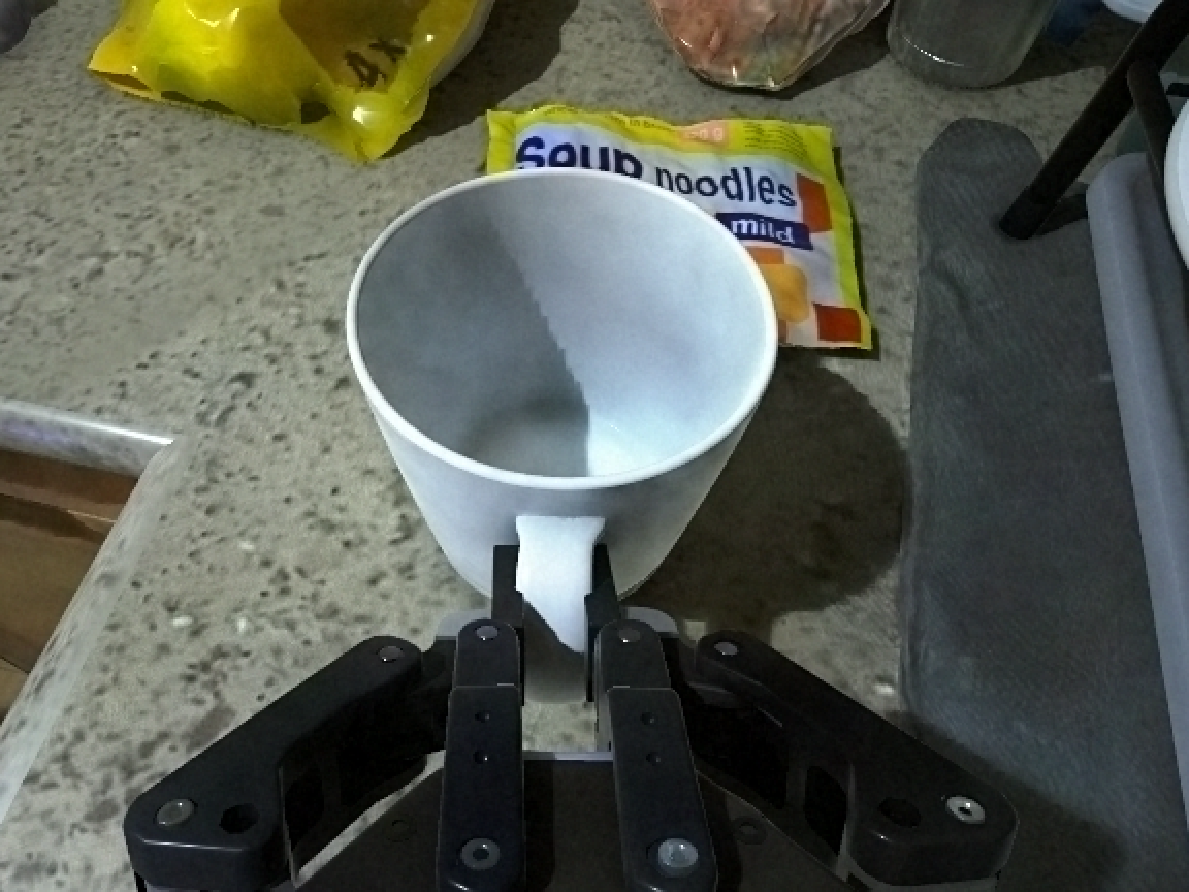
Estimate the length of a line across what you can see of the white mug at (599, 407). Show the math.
Physical size ≈ 11.5 cm
Endpoints: (472, 180), (675, 542)
Apparent size = √((675 − 472)² + (542 − 180)²) = 415 px
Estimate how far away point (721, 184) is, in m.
0.35
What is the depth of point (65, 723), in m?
0.25
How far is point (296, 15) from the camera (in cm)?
37.1
